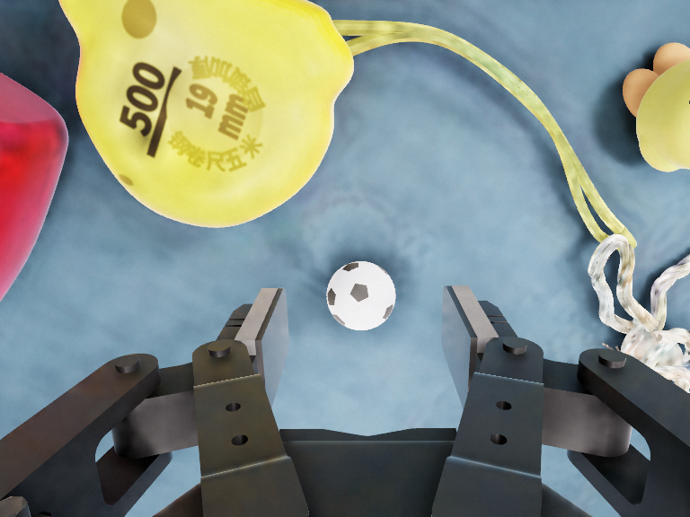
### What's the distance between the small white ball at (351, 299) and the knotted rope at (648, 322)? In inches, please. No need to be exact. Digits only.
4

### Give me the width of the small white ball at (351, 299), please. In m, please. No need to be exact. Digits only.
0.02

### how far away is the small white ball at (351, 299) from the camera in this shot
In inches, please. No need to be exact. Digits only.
6

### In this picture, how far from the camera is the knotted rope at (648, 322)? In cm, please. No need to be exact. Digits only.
17

